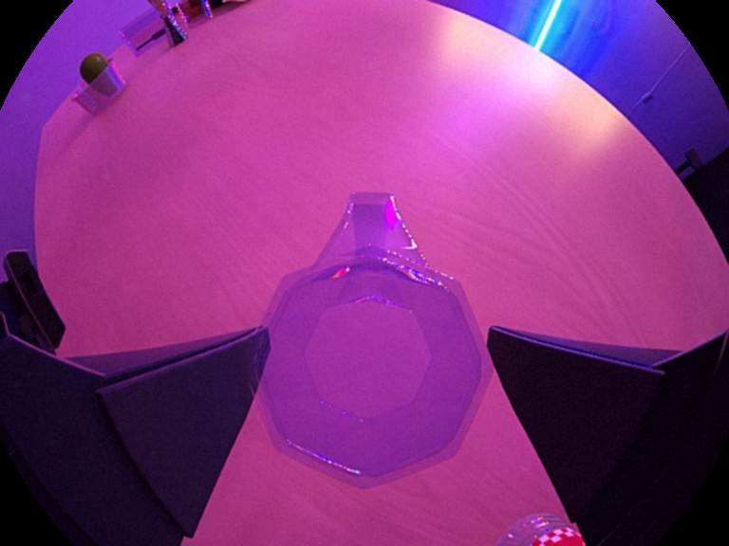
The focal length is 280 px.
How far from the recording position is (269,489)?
14.6cm

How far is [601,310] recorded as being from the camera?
0.175 m

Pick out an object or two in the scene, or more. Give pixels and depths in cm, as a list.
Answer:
- tumbler [201, 9]: 31.0 cm
- metal jigger [172, 29]: 28.6 cm
- clear mug [327, 366]: 6.3 cm

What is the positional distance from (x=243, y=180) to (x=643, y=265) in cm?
40.6

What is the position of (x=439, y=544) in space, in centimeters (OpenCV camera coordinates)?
(5.6, 20.6, 13.0)

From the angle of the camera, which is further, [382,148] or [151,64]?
[151,64]

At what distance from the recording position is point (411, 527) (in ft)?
0.446

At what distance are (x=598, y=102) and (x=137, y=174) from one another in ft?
2.080

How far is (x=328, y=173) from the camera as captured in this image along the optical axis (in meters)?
0.210

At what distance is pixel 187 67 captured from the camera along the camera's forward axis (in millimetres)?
282

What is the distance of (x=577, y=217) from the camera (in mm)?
198

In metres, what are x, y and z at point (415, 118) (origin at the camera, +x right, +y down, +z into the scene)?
(0.048, -0.145, 0.227)

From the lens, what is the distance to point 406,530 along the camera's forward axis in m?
0.135

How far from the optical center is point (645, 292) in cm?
17.6

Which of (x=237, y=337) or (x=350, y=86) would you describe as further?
(x=350, y=86)

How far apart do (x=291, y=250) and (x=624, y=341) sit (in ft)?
0.987

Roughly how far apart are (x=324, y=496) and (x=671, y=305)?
399 mm
